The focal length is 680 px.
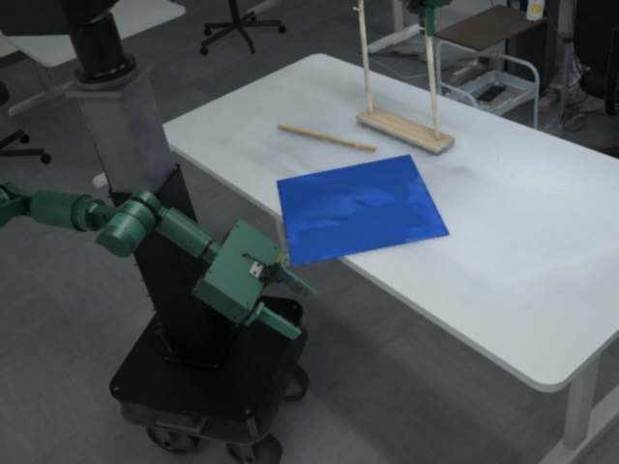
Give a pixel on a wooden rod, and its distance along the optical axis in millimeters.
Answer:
[314, 133], 2157 millimeters

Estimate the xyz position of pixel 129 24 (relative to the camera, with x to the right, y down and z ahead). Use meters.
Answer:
(-0.874, -1.005, 3.303)

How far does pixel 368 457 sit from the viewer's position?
2.080 meters

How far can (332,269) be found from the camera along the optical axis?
2798 millimetres

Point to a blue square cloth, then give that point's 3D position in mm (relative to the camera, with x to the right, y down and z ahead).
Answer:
(332, 230), at (59, -4, 1768)

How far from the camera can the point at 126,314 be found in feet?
9.069

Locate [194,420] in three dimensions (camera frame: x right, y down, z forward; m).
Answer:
(-0.318, 0.523, 1.895)

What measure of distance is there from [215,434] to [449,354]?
88.4 cm

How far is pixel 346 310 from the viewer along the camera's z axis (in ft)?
8.513

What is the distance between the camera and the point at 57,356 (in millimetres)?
2632

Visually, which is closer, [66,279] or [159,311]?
[159,311]

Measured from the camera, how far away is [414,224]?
1737 mm

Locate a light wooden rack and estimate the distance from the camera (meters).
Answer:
[431, 143], 1.982 meters

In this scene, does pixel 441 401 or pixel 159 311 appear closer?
pixel 159 311

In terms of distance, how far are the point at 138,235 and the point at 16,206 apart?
0.828 feet

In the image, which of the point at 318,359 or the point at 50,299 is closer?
the point at 318,359

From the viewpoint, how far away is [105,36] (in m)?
1.416

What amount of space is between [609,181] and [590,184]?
5.0 centimetres

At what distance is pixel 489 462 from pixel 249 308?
129.2 cm

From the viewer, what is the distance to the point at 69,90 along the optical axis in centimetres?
147.6
